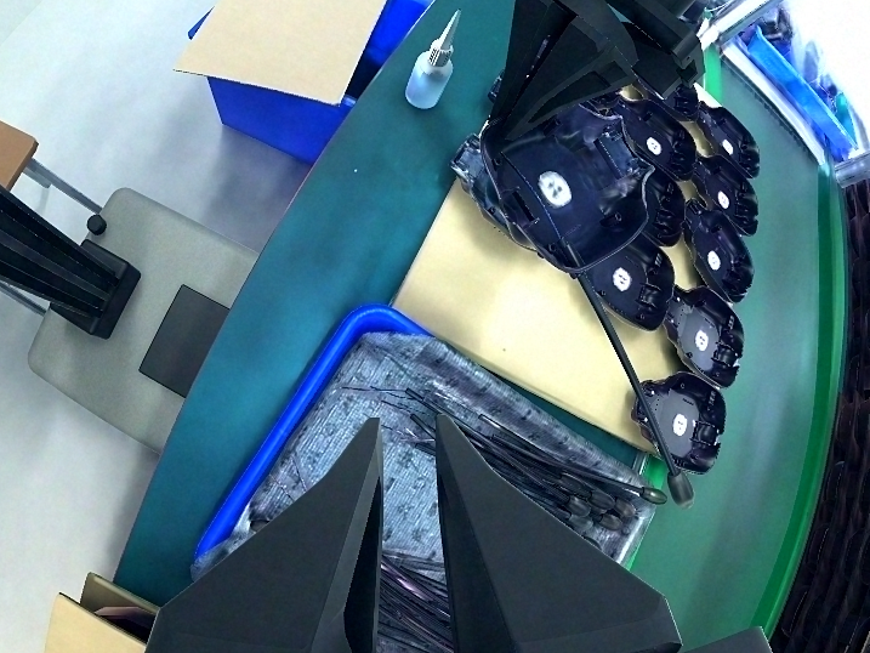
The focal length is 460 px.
Break down the path from the hand to pixel (380, 617) into its three gripper-frame parts.
Shift 2.0 centimeters to the left, 28.4 centimeters down and 7.9 centimeters forward.
How far must I push the gripper forward so the fingertips line up with pixel (385, 625)?
7.0 centimeters along the approach axis.
Vertical misalignment, gripper frame, to pixel (492, 179): how much and which way?
Moving 4.1 centimeters up aligns it.
Quick one: depth of pixel (492, 179)?
About 20.5 centimeters.
Say whether I should move up or down, in my camera's view, to point at pixel (385, 625).
That's a move down.
left or right for pixel (492, 179)
Right, judging by the image.
